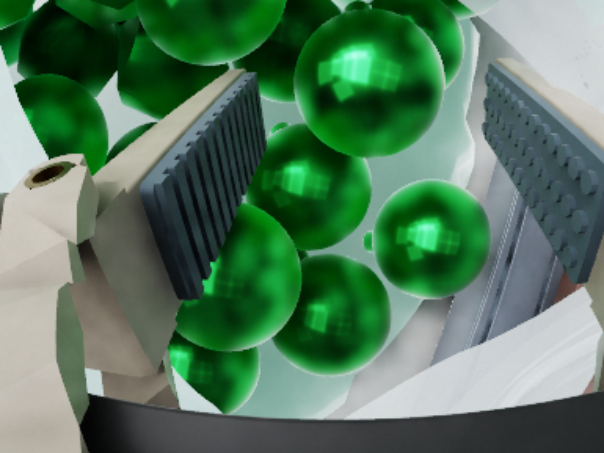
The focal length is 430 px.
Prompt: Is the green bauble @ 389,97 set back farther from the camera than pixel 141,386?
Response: Yes.

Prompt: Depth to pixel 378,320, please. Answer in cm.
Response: 12 cm.

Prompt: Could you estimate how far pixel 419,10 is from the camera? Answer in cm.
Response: 11 cm.

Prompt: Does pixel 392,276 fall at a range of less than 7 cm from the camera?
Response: No.

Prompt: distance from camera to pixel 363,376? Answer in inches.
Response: 6 in.

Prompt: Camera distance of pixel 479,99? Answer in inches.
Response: 6 in.

